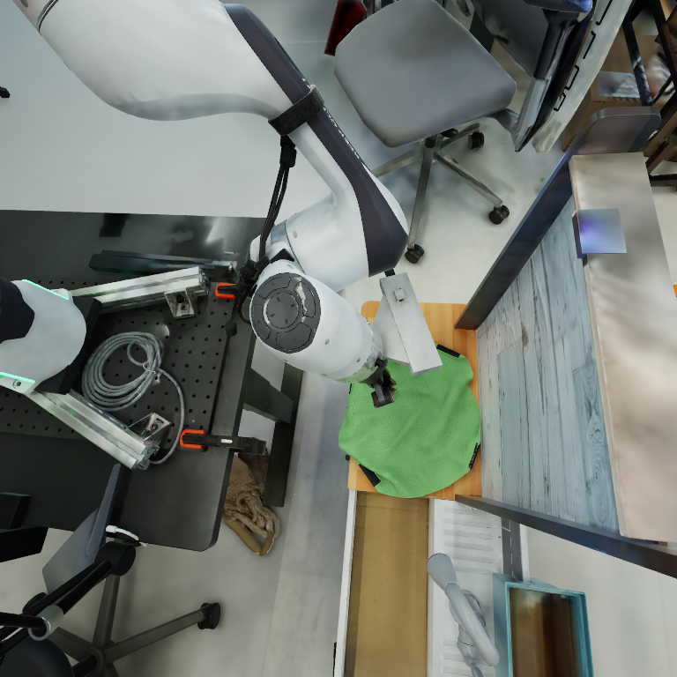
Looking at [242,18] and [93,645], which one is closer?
[242,18]

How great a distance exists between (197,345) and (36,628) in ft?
1.321

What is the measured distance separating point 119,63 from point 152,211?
170.2 centimetres

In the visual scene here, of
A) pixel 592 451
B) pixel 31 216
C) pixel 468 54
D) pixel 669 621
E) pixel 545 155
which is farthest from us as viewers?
pixel 545 155

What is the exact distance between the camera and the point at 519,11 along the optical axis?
120.0cm

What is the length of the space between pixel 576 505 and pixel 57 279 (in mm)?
924

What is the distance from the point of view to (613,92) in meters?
1.370

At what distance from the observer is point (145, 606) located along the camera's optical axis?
3.899 ft

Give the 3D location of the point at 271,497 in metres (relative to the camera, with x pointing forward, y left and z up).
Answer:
(1.225, 0.220, -0.526)

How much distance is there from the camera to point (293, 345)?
0.325 metres

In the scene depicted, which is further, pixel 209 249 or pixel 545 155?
pixel 545 155

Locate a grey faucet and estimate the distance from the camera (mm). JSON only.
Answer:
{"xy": [439, 573], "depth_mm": 509}

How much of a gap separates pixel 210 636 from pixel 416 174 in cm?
186.6

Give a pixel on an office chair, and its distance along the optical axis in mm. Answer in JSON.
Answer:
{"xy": [415, 62], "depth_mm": 1308}

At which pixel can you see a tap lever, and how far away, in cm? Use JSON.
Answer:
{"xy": [470, 656], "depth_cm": 55.5}

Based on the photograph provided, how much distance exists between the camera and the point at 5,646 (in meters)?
0.422

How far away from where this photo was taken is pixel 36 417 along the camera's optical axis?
0.650 metres

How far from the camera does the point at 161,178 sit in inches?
70.87

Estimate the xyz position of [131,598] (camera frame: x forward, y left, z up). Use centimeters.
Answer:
(120.1, 67.0, -84.1)

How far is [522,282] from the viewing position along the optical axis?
0.540 metres
